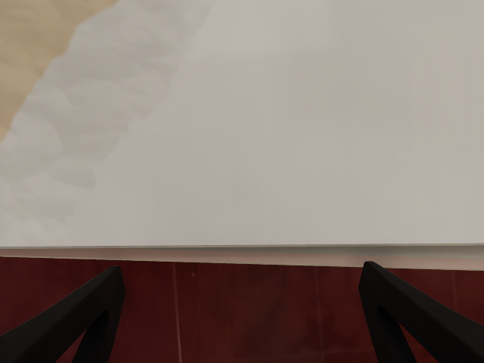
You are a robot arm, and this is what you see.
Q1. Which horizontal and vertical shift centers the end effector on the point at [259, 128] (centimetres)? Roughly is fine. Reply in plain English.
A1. 1 cm to the right and 5 cm up, roughly.

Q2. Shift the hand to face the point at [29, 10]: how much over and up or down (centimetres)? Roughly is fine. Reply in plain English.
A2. Slide 8 cm to the left and 9 cm up.

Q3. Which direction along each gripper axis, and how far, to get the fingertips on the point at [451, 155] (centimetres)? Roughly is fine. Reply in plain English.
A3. In the end effector's own frame, reaching the point at [451, 155] takes a move of 8 cm to the right, 4 cm up and 2 cm forward.

